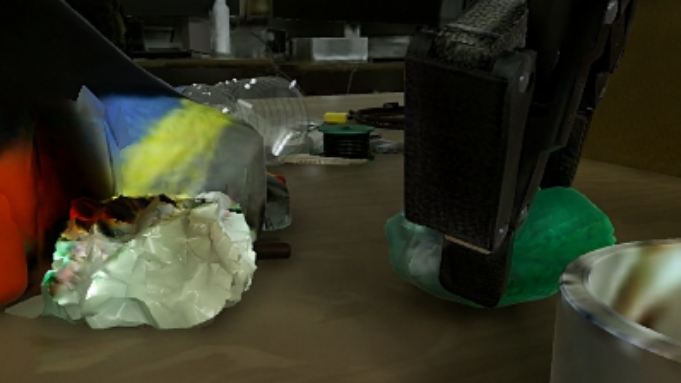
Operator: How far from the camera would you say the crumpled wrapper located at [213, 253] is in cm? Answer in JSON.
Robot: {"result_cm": 27.5}
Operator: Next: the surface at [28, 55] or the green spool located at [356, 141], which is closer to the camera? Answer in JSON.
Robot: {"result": "surface at [28, 55]"}
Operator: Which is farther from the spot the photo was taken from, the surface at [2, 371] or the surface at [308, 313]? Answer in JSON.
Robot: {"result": "surface at [308, 313]"}
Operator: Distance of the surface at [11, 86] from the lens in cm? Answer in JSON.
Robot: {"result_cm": 27.6}
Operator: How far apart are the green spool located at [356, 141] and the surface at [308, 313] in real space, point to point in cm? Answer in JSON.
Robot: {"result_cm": 34.4}
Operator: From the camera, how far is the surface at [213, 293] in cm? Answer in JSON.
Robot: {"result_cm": 25.5}
